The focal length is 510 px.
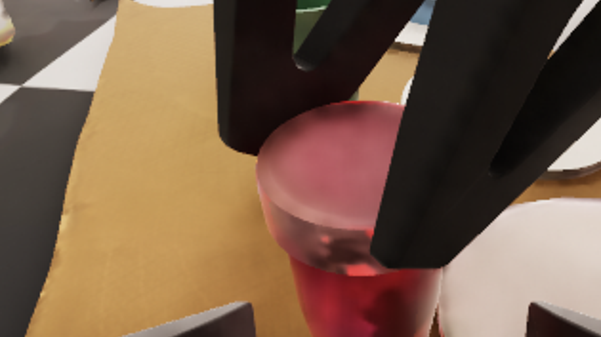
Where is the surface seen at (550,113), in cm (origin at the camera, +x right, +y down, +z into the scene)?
(3.0, -0.7, 5.8)

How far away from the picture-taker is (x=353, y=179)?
6.9 cm

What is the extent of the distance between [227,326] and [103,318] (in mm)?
55

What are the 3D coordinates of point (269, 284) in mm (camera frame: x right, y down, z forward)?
(-7, 28, 123)

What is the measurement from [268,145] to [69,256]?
8.6 cm

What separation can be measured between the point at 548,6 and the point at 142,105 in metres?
0.170

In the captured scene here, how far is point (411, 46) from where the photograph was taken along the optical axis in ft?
0.679

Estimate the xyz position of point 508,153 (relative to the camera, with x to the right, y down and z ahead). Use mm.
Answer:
(25, -2, 58)

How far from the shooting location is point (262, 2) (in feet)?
0.233

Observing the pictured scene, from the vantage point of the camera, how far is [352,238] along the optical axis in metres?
0.063

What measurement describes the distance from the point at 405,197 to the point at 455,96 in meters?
0.012

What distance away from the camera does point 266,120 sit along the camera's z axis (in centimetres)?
8.0

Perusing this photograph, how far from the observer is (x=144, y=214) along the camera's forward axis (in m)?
0.150

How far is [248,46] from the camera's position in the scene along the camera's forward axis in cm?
7.2

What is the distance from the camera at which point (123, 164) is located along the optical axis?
0.169m

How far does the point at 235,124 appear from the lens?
77 millimetres

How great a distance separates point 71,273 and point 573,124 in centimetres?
12.1
